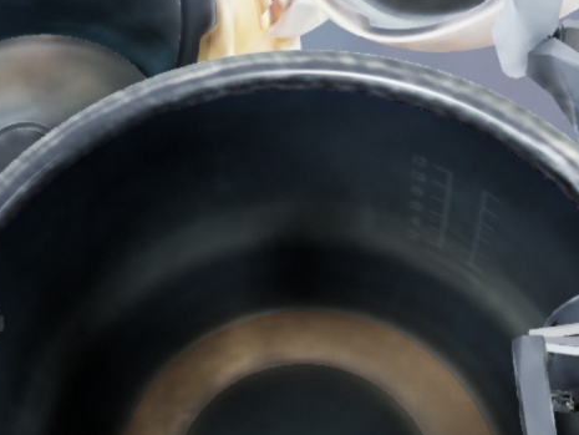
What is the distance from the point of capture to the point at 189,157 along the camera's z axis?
0.362 m

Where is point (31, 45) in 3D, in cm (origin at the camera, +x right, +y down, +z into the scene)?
(-16.2, -10.8, 61.4)

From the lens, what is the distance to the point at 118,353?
0.425 meters

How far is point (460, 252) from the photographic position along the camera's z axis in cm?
40.0

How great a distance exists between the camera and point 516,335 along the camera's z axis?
0.406 meters

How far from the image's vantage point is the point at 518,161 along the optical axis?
12.68 inches

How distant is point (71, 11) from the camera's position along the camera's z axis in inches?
24.96

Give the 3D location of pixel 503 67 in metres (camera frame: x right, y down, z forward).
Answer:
(0.029, -0.021, 0.140)

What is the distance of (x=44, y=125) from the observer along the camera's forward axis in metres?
0.585

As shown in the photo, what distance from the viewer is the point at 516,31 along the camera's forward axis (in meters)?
0.133

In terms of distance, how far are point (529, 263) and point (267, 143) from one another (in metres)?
0.104

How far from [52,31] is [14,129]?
0.276ft

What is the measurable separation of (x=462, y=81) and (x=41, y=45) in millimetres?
362

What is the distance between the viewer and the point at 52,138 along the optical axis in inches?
12.90

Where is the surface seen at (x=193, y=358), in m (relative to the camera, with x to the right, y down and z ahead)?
(-0.042, 0.062, 0.429)

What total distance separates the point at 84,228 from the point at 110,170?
0.094 ft
